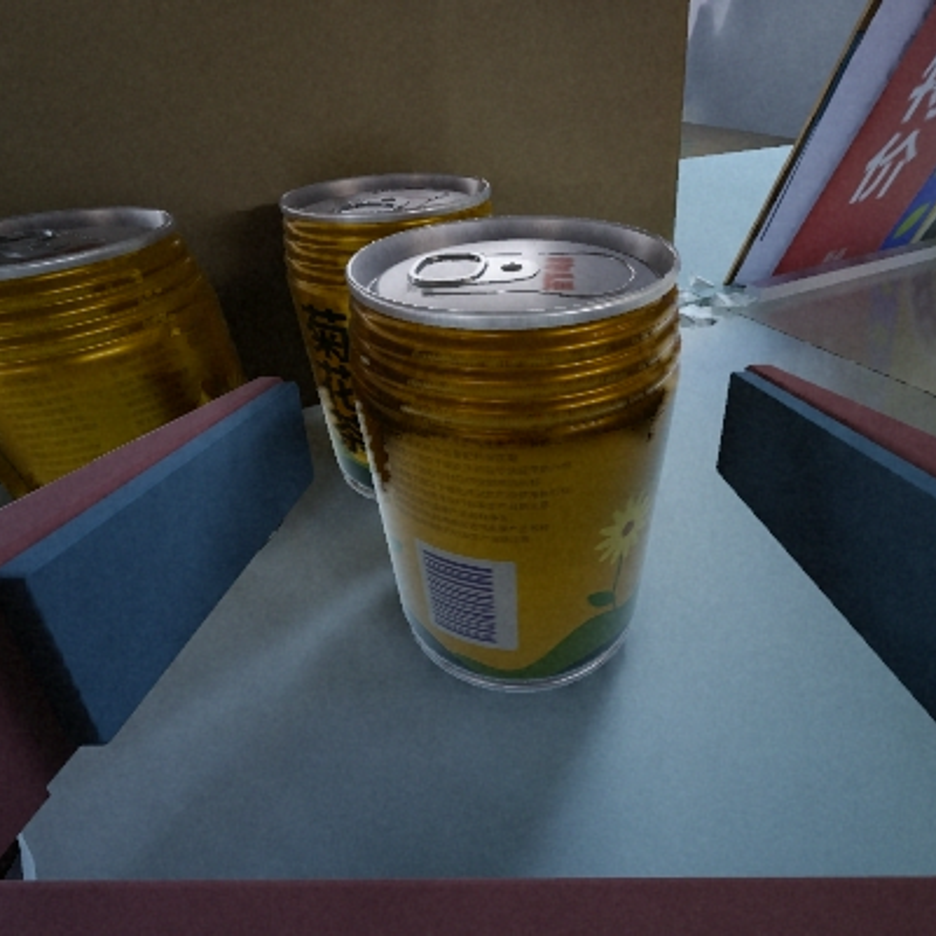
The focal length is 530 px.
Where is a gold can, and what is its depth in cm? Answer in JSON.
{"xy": [525, 422], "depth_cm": 7.8}
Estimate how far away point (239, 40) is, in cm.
16.0
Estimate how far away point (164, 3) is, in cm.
14.9
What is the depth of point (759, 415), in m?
0.083
